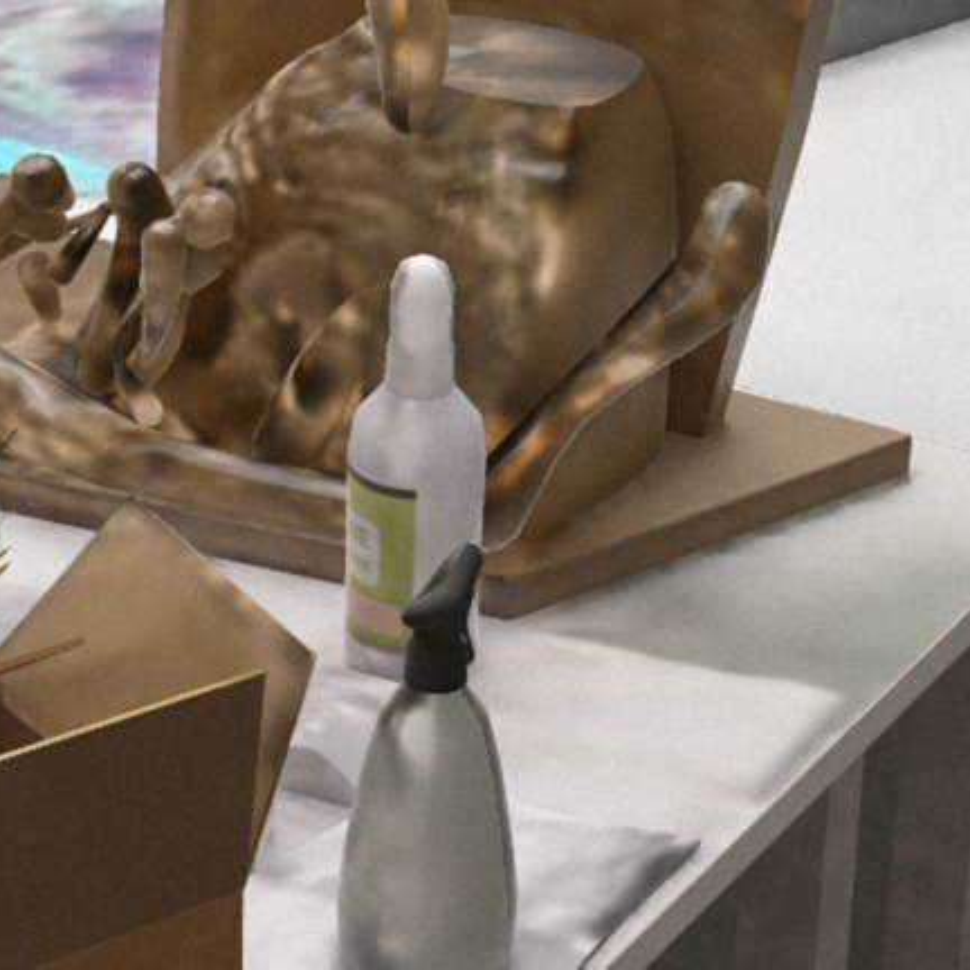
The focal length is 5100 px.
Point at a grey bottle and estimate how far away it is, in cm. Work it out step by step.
Pixel: (461, 906)
Endpoints: (348, 826), (511, 826)
Apparent size = 511 − 348 = 163 px
Actual size ≈ 7.5 cm
Depth = focal length × actual size / apparent size = 5100 × 7.5 / 163 = 234.7 cm
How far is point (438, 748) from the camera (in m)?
2.31
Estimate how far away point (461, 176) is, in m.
2.65
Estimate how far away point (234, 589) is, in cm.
210.8
